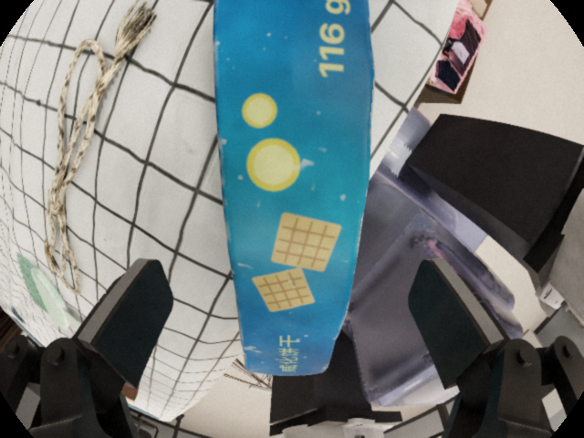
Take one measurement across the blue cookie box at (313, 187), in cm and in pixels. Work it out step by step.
Real size ≈ 4.6 cm
Endpoints: (221, 187), (367, 187)
Apparent size = 367 − 221 = 146 px
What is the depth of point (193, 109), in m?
0.101
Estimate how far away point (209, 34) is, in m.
0.084
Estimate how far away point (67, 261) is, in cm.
15.6
